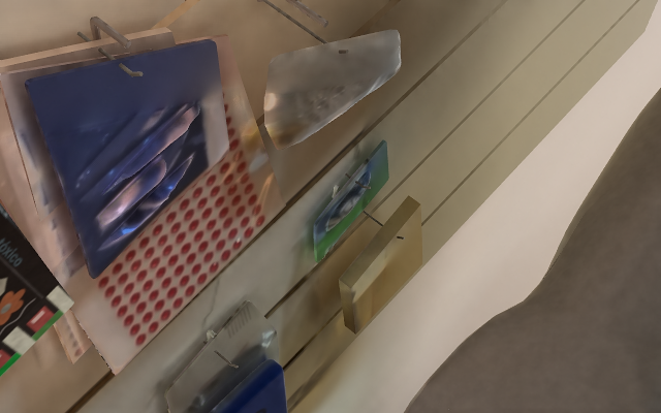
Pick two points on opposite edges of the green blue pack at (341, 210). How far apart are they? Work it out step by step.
Actual size: about 6.3 cm
Edges: (314, 244), (387, 156)
Size in the image = sqrt((387 - 314)^2 + (244 - 156)^2) = 114 px
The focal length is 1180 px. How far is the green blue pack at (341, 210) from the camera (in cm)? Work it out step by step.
Distance from the camera = focal length * actual size / size in the image = 1180 * 6.3 / 114 = 65.2 cm
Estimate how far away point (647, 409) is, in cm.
41.6
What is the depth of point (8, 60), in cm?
32.2
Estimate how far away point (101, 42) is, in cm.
35.1
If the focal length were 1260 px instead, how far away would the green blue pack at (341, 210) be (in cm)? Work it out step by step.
Distance from the camera = focal length * actual size / size in the image = 1260 * 6.3 / 114 = 69.6 cm
